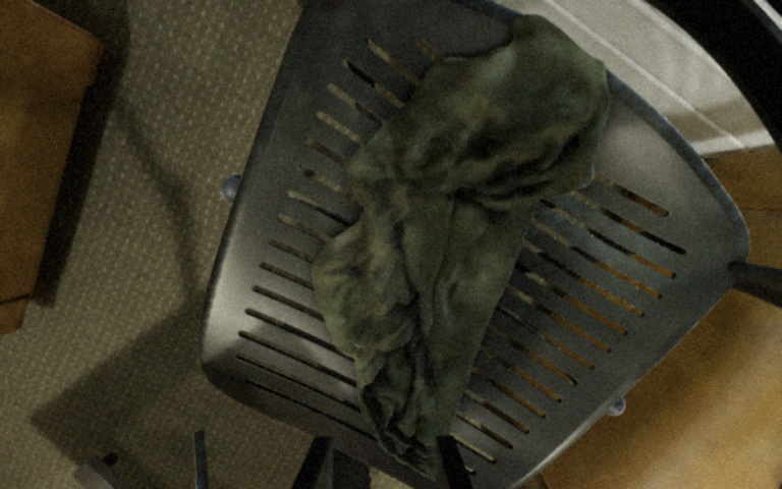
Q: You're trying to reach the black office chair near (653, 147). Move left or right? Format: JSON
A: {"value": "right"}
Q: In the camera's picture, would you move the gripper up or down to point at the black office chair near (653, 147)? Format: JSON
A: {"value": "up"}
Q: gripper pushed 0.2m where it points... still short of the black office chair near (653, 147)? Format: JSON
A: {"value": false}
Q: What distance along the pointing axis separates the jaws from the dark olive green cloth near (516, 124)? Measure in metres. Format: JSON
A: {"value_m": 0.104}
